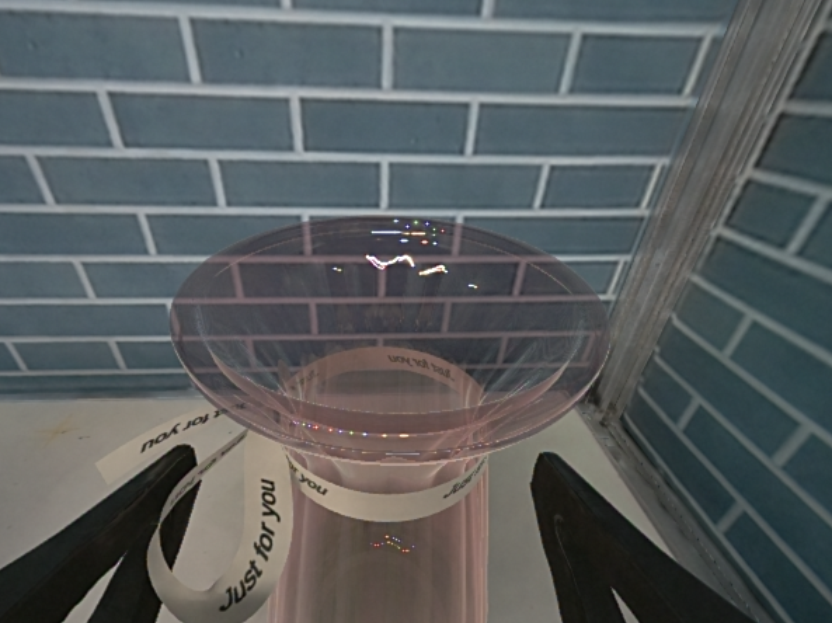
The spot at <808, 143> sits 12.6 inches from the gripper's fingertips.
The separation between the fingertips and the spot at <679, 270> measures 12.9 inches.
Relative to my fingers, the spot at <45, 373> is on my left.
The spot at <45, 373> sits 13.9 inches from the camera.
